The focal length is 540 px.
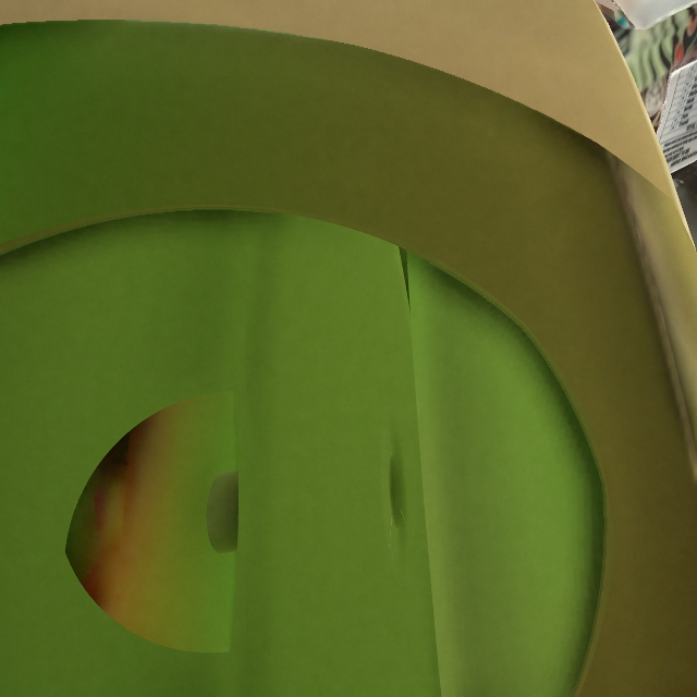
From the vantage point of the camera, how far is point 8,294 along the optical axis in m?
0.02

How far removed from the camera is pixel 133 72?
20 mm

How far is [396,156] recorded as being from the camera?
0.02 metres

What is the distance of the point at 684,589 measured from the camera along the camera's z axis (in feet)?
0.05

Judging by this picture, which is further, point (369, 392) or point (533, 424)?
point (369, 392)

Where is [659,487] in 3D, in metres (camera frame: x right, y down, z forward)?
(0.009, 0.004, 0.016)

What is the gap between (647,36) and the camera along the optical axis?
21.2 centimetres

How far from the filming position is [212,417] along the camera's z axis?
6.4 centimetres

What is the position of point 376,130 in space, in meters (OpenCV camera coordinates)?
(0.001, -0.008, 0.020)

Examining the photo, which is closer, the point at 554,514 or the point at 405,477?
the point at 554,514

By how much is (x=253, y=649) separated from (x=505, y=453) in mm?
10

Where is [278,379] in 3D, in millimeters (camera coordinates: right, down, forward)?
(-3, 1, 22)

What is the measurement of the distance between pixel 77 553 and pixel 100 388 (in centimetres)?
2.8

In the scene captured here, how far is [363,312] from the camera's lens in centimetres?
4.1

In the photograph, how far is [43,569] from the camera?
15mm

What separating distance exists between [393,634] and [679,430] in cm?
2.9

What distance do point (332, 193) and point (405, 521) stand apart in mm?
39

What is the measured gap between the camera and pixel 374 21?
0.02 m

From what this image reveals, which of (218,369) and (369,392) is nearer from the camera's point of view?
(218,369)
